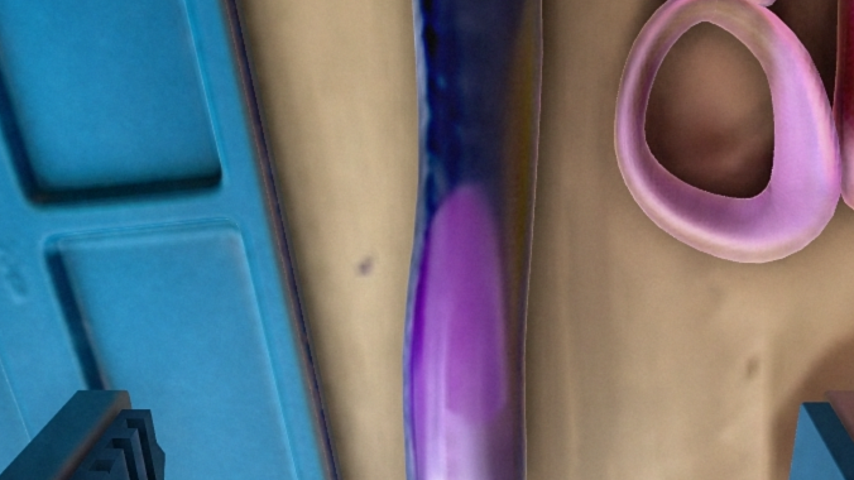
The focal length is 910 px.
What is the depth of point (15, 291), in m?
0.125
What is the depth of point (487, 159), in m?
0.109
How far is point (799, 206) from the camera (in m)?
0.115
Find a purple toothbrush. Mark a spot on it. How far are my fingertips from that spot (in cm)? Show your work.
Where the fingertips would meet: at (477, 476), depth ≈ 10.9 cm
Purple toothbrush: at (469, 118), depth ≈ 10.6 cm
Ahead = object depth − fingertip depth = 10.6 − 10.9 = -0.3 cm
Right of the fingertips ≈ -0.1 cm
Down from the fingertips ≈ -4.2 cm
Straight-line distance = √(ahead² + right² + down²) = √((-0.3)² + (-0.1)² + (-4.2)²) = 4.2 cm
